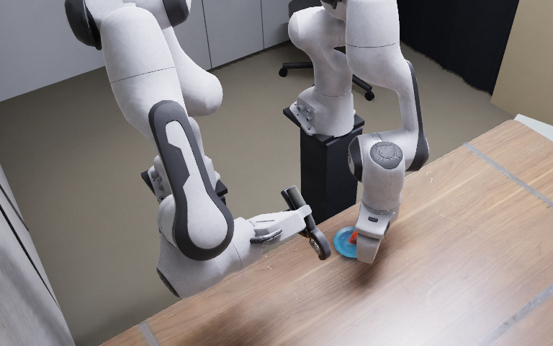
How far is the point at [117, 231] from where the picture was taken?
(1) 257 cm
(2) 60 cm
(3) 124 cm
(1) 257 cm
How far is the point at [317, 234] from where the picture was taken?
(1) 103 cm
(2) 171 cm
(1) 103 cm
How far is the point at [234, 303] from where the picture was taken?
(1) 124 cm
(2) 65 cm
(1) 124 cm
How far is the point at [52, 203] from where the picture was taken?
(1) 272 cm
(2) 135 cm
(1) 272 cm
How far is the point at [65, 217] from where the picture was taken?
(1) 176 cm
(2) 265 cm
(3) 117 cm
(2) 265 cm
